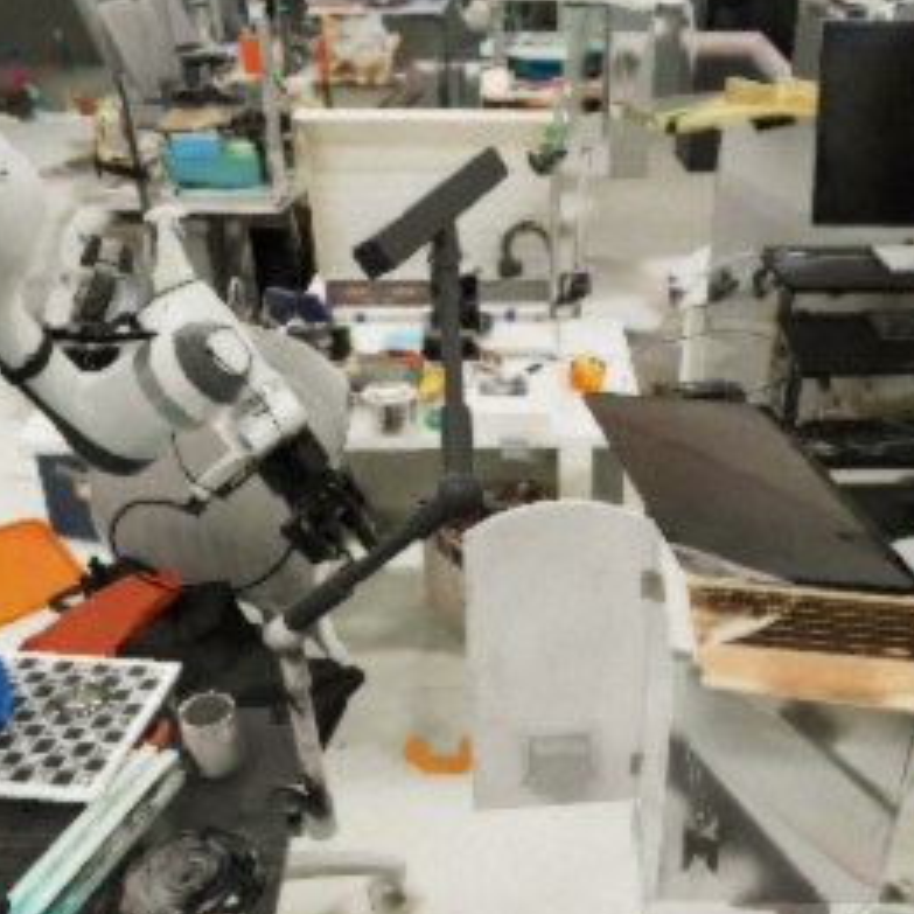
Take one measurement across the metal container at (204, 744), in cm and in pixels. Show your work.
Real size ~ 8.5 cm
Edge pixels: (209, 693), (215, 777)
Size in the image = sqrt((215 - 209)**2 + (777 - 693)**2) = 84 px
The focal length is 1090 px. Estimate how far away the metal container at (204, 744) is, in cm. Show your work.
Distance from the camera = focal length * real size / size in the image = 1090 * 8.5 / 84 = 110.3 cm
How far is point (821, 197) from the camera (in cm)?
245.5
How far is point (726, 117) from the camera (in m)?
2.71
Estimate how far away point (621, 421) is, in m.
1.25
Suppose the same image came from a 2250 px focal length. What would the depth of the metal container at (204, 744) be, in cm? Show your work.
Distance from the camera = focal length * real size / size in the image = 2250 * 8.5 / 84 = 227.7 cm
